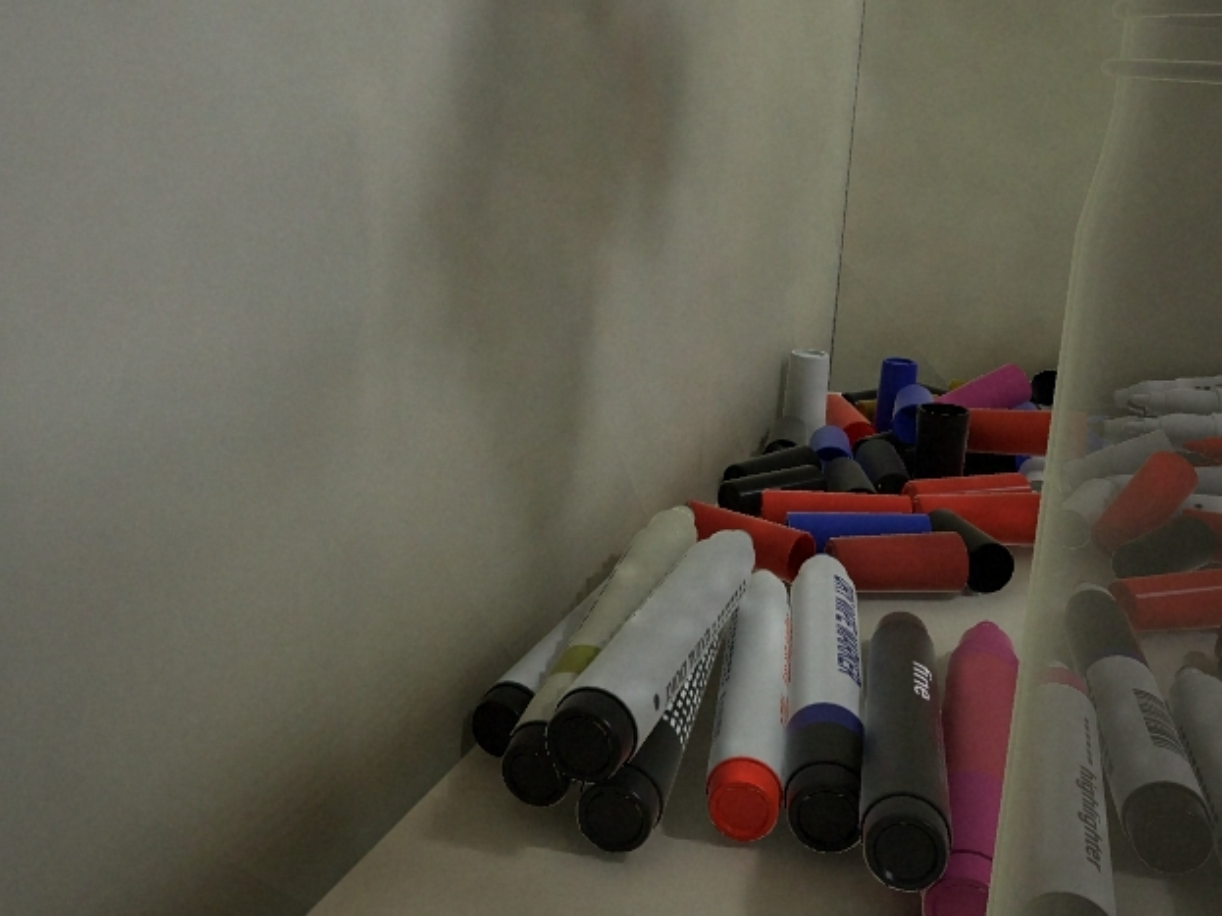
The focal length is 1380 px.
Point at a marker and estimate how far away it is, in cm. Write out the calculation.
Pixel: (758, 663)
Endpoints: (718, 702), (786, 707)
Apparent size = √((786 − 718)² + (707 − 702)²) = 68 px
Physical size ≈ 1.5 cm
Distance = focal length × physical size ÷ apparent size = 1380 × 1.5 ÷ 68 = 30.4 cm
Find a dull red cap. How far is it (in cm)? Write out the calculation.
Pixel: (869, 559)
Endpoints: (896, 534), (896, 592)
Apparent size = 592 − 534 = 58 px
Physical size ≈ 1.7 cm
Distance = focal length × physical size ÷ apparent size = 1380 × 1.7 ÷ 58 = 40.4 cm
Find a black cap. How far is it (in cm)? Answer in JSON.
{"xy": [948, 430], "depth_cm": 47.7}
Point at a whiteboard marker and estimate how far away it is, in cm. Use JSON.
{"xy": [820, 742], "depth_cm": 28.6}
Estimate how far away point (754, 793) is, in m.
0.276
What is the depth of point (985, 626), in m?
0.353
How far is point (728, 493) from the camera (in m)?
0.467
